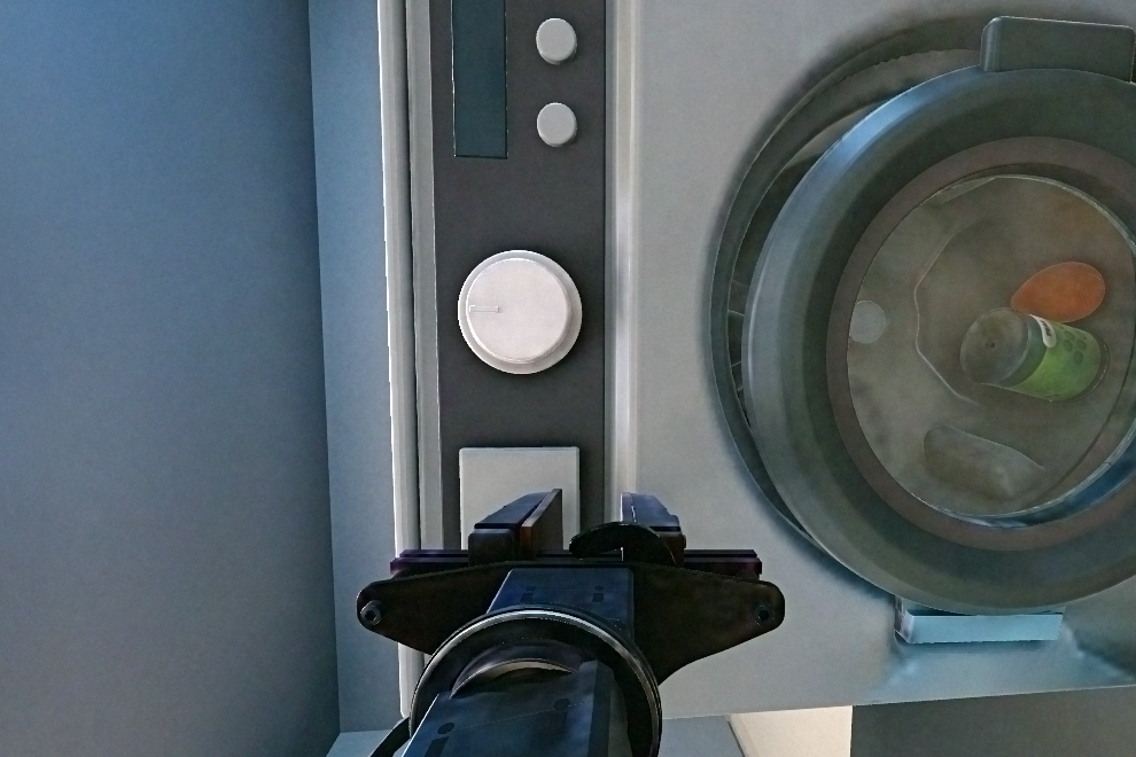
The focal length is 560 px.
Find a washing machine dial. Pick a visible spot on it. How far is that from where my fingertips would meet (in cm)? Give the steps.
Where the fingertips would meet: at (590, 521), depth ≈ 19.8 cm
Washing machine dial: at (527, 288), depth ≈ 21.5 cm
Forward = object depth − fingertip depth = 21.5 − 19.8 = 1.7 cm
Right of the fingertips ≈ -2.6 cm
Down from the fingertips ≈ -8.6 cm
Distance = √(forward² + right² + down²) = √(1.7² + (-2.6)² + (-8.6)²) = 9.1 cm
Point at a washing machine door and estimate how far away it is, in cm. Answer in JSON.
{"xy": [1047, 391], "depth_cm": 24.5}
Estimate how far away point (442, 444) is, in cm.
23.6
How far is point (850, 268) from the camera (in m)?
0.222
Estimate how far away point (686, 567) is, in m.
0.149
